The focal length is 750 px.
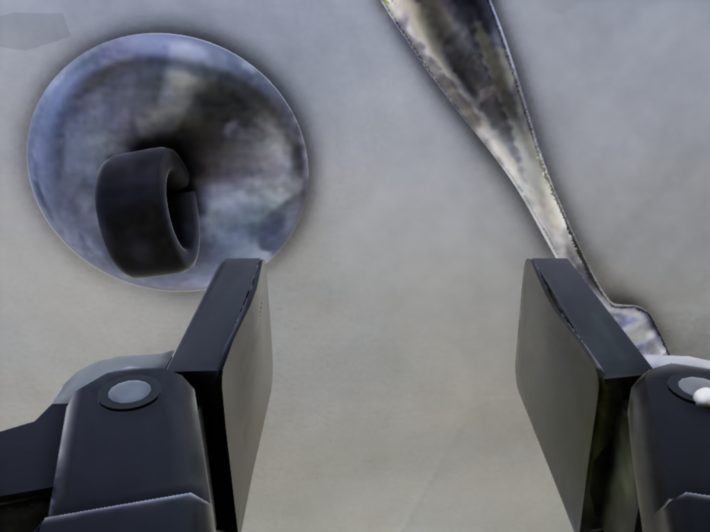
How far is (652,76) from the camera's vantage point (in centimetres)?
21.1

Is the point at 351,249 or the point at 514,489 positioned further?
the point at 514,489

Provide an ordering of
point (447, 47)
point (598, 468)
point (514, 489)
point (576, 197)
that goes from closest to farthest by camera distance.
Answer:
point (598, 468)
point (447, 47)
point (576, 197)
point (514, 489)

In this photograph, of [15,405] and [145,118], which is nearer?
[145,118]

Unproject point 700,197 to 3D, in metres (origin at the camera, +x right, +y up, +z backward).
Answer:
(0.106, 0.021, -0.230)

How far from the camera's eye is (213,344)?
0.085 metres

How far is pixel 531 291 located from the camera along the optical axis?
0.109m

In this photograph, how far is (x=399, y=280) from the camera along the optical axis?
0.791ft

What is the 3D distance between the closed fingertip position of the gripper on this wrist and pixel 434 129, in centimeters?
11.0

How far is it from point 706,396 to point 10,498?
6.2cm

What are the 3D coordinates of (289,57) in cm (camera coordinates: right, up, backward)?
(-1.8, 5.7, -20.6)

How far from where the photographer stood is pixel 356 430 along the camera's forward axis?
27.1 cm

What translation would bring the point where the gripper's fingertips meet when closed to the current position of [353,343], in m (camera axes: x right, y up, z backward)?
(-0.006, -0.018, -0.134)

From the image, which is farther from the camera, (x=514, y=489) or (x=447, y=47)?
(x=514, y=489)

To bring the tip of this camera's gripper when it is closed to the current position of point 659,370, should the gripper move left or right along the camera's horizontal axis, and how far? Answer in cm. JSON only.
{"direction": "right", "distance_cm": 2.4}

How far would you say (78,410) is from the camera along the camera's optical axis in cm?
6.8

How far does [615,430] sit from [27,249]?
200 millimetres

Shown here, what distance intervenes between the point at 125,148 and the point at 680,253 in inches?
6.73

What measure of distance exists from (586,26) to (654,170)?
5.0 centimetres

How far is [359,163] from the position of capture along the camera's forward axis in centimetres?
22.2

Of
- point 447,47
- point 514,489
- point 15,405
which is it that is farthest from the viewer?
point 514,489

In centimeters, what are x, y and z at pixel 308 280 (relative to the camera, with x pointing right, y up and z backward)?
(-1.5, -0.5, -24.0)

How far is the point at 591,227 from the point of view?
9.21 inches

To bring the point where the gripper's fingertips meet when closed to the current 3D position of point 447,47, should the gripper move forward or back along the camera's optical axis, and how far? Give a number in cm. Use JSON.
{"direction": "forward", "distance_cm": 8.2}

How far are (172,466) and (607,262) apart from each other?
20.4 cm

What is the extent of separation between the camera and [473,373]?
0.853ft

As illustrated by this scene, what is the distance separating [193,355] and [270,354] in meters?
0.035
